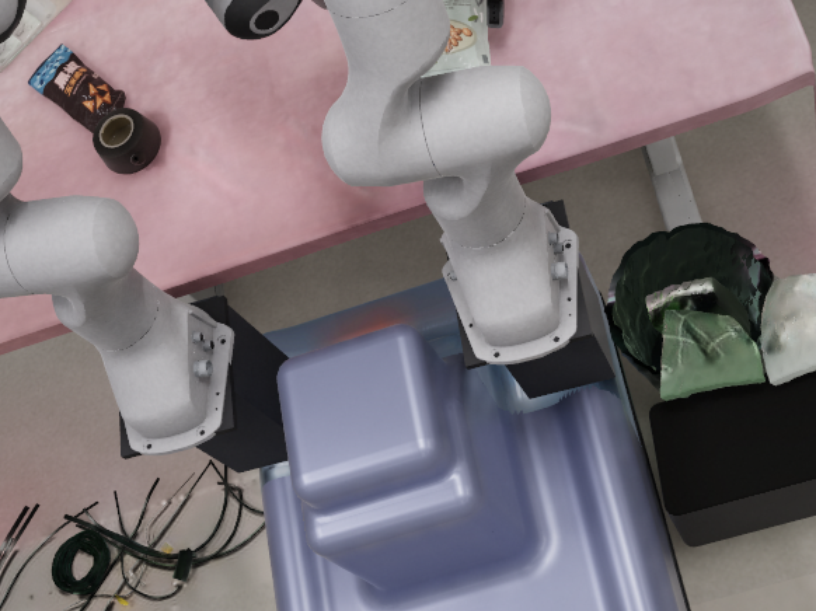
Question: Planning a pinch grasp: is the black container at (118, 142) narrower than the 0.07 m finger gap? True or false?
Answer: False.

Question: Range to the black container at (118, 142)? [meters] Reply in plain English.
Answer: The black container at (118, 142) is at a depth of 1.93 m.

